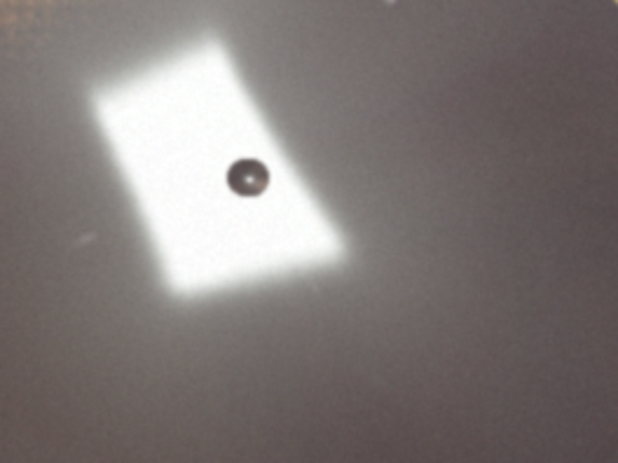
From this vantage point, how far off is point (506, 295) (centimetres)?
9.0 centimetres
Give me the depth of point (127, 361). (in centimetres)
8.3 centimetres
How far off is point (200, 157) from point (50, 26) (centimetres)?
2.2 centimetres
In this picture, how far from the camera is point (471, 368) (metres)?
0.087 metres
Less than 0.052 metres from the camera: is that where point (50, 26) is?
nope
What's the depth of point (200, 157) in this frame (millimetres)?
92 millimetres
